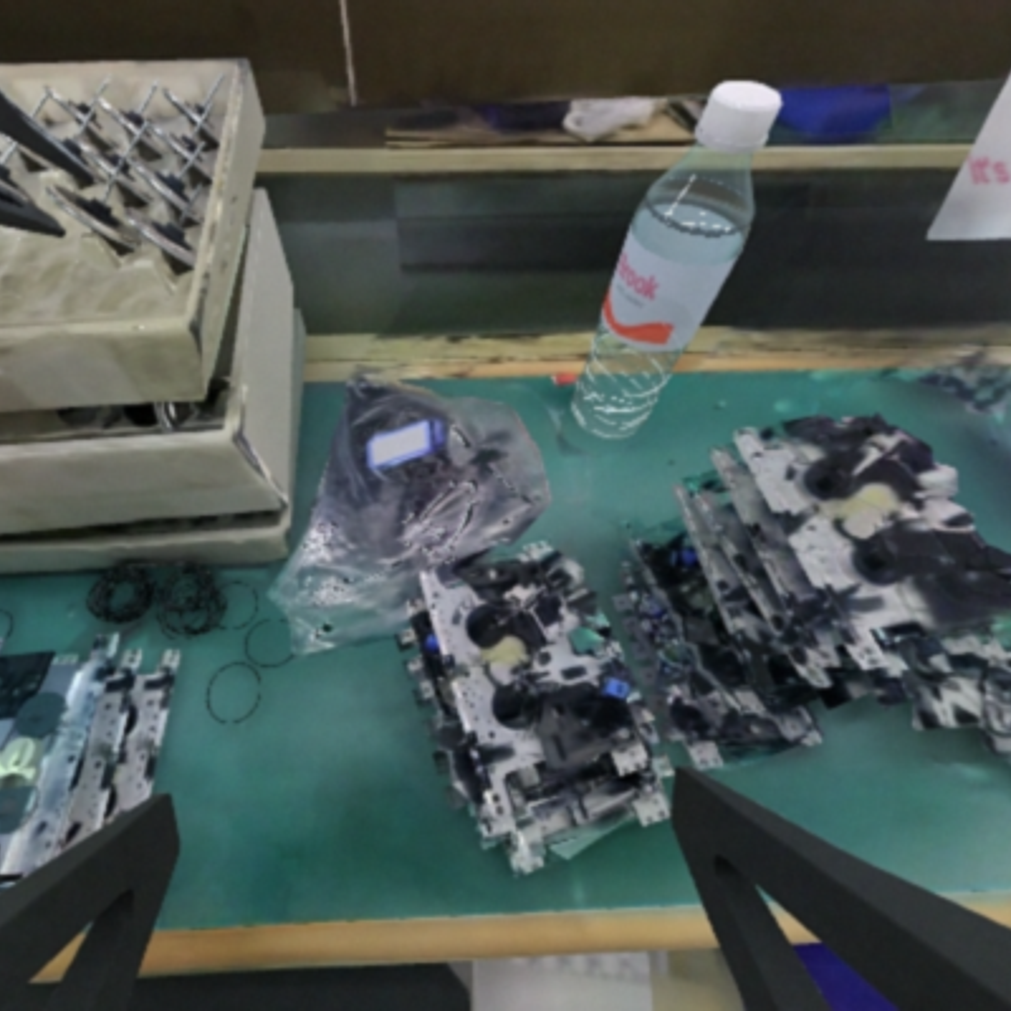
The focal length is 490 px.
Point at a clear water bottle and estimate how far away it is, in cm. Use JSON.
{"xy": [693, 246], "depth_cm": 25.7}
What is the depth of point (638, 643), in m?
0.31
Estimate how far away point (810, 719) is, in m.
0.29
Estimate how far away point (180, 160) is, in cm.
26.5
